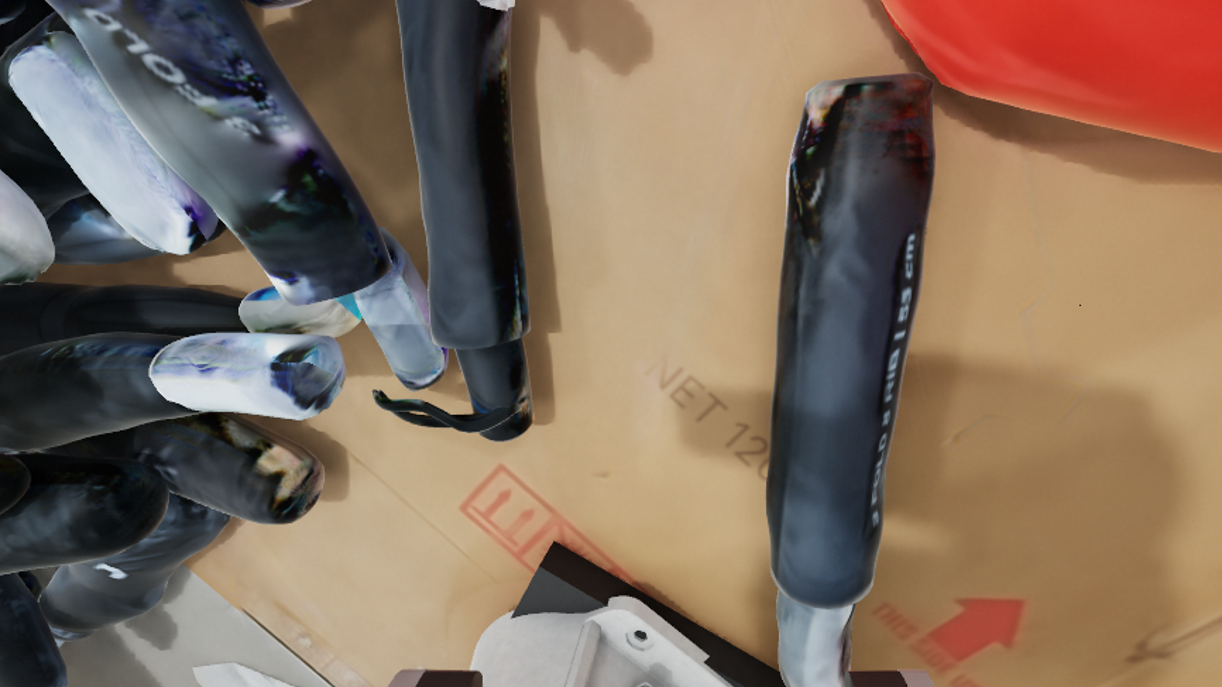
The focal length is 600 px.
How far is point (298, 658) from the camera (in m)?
0.454
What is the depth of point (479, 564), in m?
0.392
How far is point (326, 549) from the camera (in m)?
0.416
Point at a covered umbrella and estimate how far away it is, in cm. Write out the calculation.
Position in the image: (829, 381)
Edges: (773, 384), (900, 393)
Size in the image = sqrt((900 - 773)**2 + (393 - 384)**2) = 127 px
Actual size ~ 5.8 cm
Distance = focal length * actual size / size in the image = 600 * 5.8 / 127 = 27.4 cm
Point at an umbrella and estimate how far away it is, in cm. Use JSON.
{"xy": [144, 384], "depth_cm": 27.8}
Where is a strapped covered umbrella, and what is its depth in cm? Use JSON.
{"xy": [443, 119], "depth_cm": 25.9}
